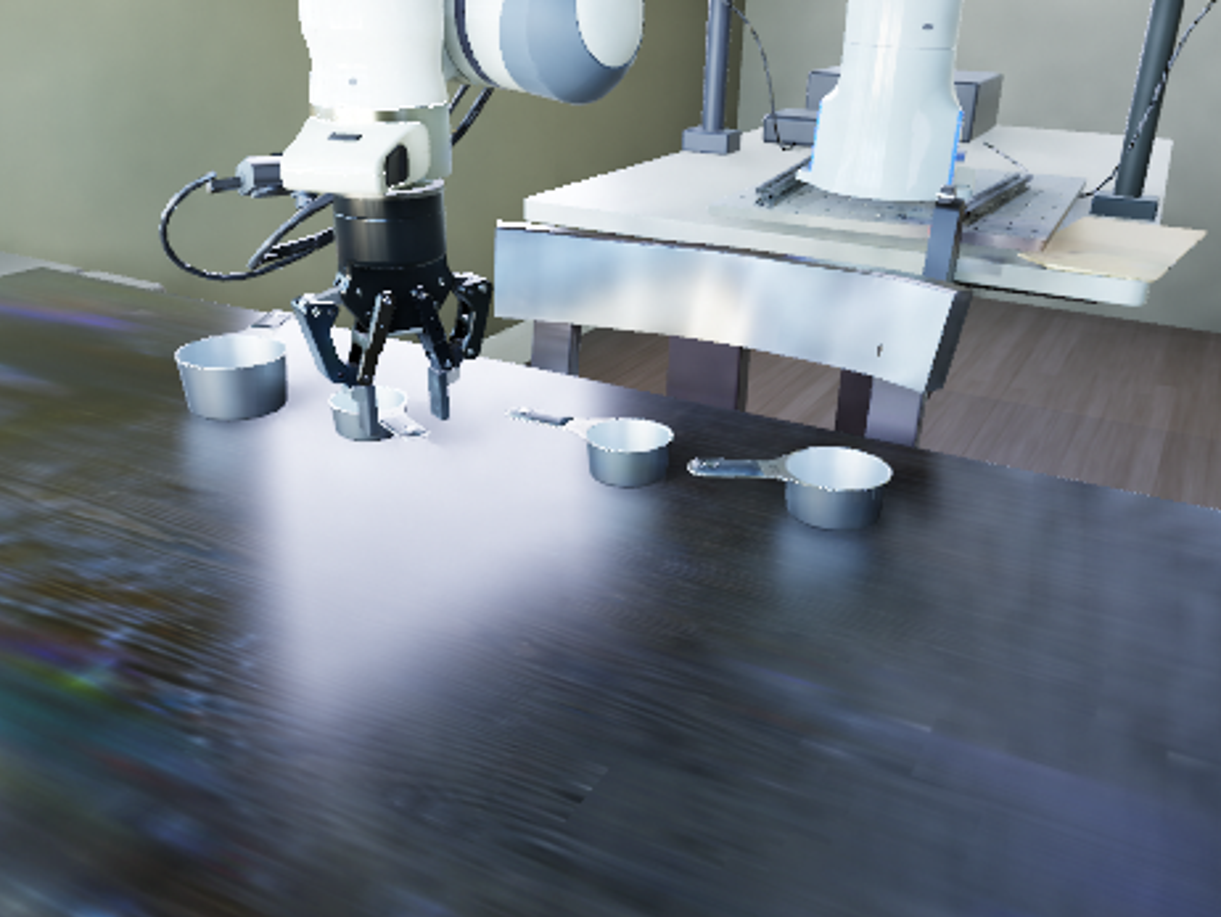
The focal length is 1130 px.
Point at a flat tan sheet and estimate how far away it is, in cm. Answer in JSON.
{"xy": [1137, 241], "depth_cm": 112.5}
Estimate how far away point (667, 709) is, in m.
0.571
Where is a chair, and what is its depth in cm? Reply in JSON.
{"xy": [817, 307], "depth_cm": 97.4}
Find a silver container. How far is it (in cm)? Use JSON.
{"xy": [643, 445], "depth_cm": 85.2}
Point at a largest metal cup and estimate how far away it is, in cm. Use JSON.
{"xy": [257, 379], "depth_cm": 88.9}
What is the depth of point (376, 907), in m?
0.445
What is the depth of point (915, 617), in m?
0.663
